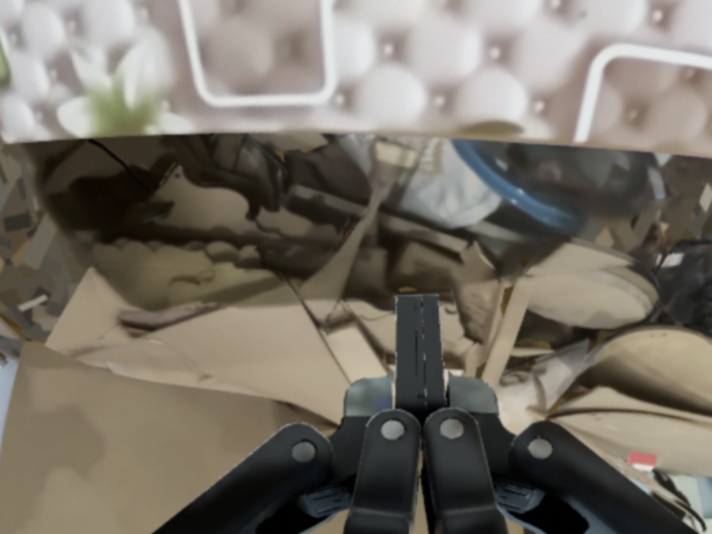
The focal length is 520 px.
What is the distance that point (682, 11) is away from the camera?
0.19 metres

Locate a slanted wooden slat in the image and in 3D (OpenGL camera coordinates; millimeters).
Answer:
(495,364), at (245, -175, -887)

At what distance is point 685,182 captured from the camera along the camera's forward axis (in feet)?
2.68

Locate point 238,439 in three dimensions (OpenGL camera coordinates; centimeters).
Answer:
(-23.7, -34.2, -98.1)

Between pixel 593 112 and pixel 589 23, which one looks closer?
pixel 589 23

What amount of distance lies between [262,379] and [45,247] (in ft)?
1.53

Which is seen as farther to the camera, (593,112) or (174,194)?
(174,194)

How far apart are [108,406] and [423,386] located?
1.00m

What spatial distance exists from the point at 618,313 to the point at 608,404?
177 millimetres

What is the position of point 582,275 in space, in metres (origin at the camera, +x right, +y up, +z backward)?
(0.347, -0.014, -0.747)

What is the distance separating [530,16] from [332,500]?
0.718ft

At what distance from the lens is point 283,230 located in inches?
35.23

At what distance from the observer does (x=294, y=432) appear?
10.5cm

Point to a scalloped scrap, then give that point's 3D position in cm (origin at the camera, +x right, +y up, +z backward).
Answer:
(186, 241), at (-26.6, 3.9, -78.6)

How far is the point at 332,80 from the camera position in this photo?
25.7 cm

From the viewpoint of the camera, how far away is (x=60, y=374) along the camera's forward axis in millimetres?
938

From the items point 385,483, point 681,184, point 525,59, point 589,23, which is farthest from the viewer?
point 681,184

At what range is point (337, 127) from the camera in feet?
0.91

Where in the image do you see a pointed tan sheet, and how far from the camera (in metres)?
(701,442), 0.845 metres

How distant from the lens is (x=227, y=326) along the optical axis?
763 millimetres
